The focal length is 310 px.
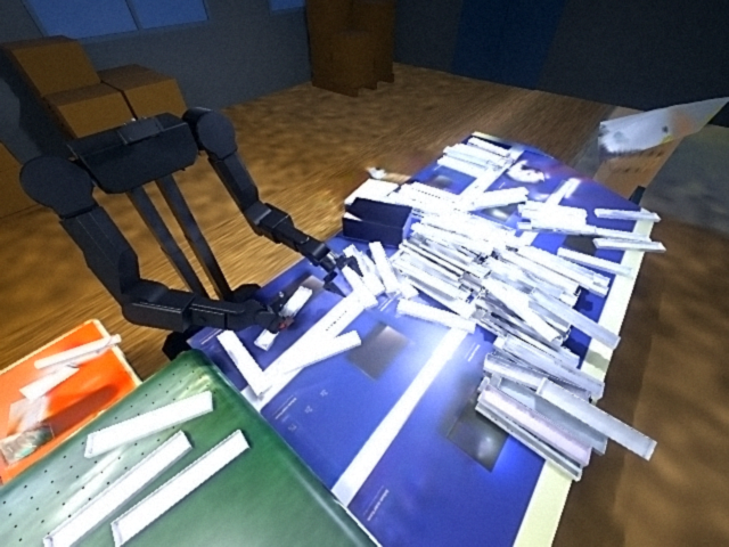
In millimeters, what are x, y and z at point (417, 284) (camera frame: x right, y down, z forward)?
(219, 45, 1268)

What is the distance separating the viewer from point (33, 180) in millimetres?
672

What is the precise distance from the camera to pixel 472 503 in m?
0.803

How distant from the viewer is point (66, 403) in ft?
2.996

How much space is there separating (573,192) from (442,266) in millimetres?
1121

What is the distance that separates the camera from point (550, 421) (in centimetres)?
88.8

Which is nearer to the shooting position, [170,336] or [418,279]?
[418,279]

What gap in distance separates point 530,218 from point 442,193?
1.581 feet

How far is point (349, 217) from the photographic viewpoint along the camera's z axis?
1469mm

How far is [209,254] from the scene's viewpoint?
124.4cm

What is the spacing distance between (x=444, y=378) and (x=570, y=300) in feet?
1.921

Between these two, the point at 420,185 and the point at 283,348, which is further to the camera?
the point at 420,185

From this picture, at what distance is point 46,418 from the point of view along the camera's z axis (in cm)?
88.5

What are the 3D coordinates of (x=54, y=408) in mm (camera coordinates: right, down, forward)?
(-917, 399, 904)

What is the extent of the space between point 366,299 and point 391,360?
0.947 ft

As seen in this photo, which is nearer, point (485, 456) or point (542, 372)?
point (485, 456)

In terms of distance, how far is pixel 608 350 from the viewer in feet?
3.615
